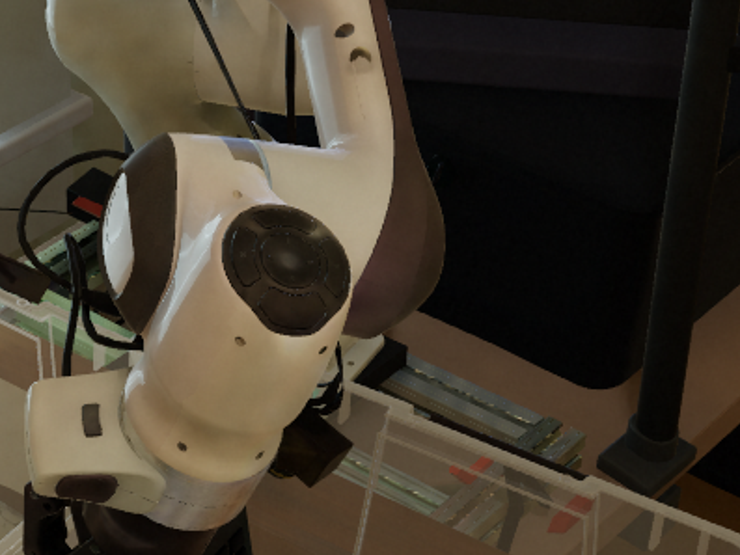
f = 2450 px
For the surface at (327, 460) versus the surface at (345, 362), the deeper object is the surface at (345, 362).
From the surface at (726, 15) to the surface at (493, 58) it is 0.37 meters.
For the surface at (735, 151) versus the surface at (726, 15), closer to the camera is the surface at (726, 15).
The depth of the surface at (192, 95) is 1.77 meters.
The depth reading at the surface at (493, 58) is 2.09 meters.
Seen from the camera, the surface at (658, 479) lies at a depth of 1.97 meters.
